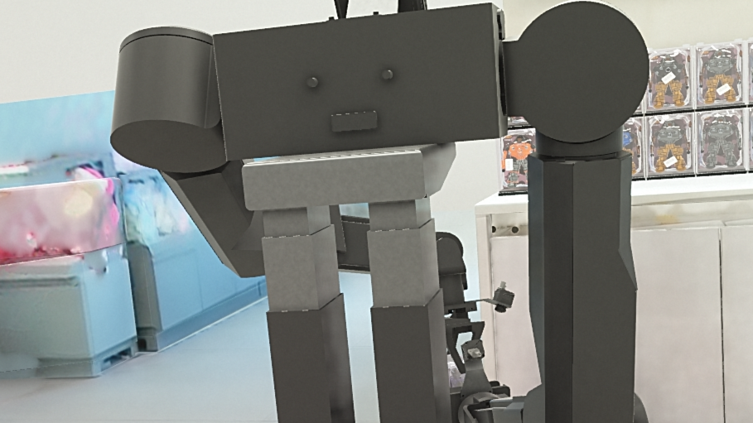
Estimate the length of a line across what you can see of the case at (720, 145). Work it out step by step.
Real span ≈ 11.5 cm
Opposite edges: (720, 110), (721, 175)
Span in pixels = √((721 − 720)² + (175 − 110)²) = 65 px
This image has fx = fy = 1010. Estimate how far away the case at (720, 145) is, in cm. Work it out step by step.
Distance from the camera = focal length × real span ÷ span in pixels = 1010 × 11.5 ÷ 65 = 178.7 cm
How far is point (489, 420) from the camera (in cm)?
129.2
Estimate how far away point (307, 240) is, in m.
0.868
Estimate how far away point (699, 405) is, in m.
1.668
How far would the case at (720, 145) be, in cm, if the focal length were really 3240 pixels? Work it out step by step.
Distance from the camera = focal length × real span ÷ span in pixels = 3240 × 11.5 ÷ 65 = 573.2 cm
